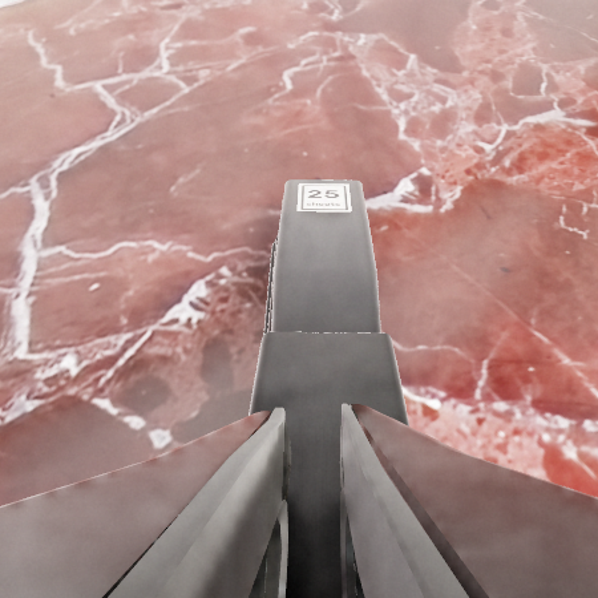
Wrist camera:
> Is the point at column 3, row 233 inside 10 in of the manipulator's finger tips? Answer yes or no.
Yes
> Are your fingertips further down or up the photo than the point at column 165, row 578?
Up
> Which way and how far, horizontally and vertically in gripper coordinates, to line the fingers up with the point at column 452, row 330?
4.4 cm right and 2.0 cm down
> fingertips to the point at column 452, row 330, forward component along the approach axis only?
~10.7 cm
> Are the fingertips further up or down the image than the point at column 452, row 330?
Down
